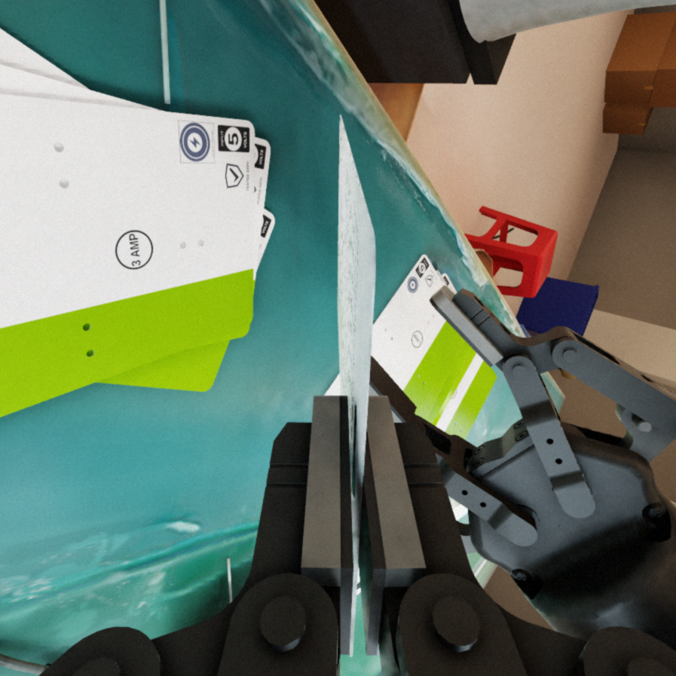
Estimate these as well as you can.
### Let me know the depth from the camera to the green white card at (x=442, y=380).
428 millimetres

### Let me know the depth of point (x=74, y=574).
200 millimetres

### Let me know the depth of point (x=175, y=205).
174 millimetres

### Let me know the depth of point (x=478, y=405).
482 millimetres

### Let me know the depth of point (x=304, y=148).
232 millimetres

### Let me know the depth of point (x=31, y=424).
162 millimetres

